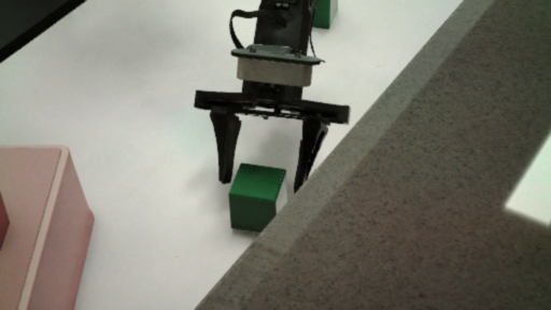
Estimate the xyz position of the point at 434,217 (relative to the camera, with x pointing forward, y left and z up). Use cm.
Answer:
(87.2, -14.2, -5.6)

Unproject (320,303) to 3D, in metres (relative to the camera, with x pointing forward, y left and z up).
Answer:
(0.803, -0.037, -0.121)

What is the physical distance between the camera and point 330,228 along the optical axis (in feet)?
2.84

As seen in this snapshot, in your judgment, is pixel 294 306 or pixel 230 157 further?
pixel 230 157

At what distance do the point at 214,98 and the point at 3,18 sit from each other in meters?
0.44

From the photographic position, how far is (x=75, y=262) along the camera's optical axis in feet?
3.10

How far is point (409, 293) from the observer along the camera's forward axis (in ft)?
2.65

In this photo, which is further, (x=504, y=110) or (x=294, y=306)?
(x=504, y=110)

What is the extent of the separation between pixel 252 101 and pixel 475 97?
0.23 m

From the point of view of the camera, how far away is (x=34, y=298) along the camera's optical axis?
0.82m

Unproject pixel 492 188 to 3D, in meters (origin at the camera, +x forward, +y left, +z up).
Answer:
(0.899, -0.199, -0.031)

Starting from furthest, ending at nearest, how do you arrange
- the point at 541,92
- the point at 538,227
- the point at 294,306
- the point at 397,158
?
the point at 541,92 > the point at 397,158 > the point at 538,227 > the point at 294,306

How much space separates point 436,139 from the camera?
0.95 metres

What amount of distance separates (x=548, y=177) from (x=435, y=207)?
11.6 cm

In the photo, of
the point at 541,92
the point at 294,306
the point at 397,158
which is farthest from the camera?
the point at 541,92

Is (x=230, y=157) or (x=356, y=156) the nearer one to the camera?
(x=356, y=156)

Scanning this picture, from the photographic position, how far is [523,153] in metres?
0.93

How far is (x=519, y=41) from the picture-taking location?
1.07m

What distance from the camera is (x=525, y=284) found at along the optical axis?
0.81 meters

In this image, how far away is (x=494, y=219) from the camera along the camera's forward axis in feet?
2.85

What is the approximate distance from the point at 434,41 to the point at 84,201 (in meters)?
0.41

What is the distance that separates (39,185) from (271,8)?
290 mm

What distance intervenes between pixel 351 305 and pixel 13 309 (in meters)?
0.28
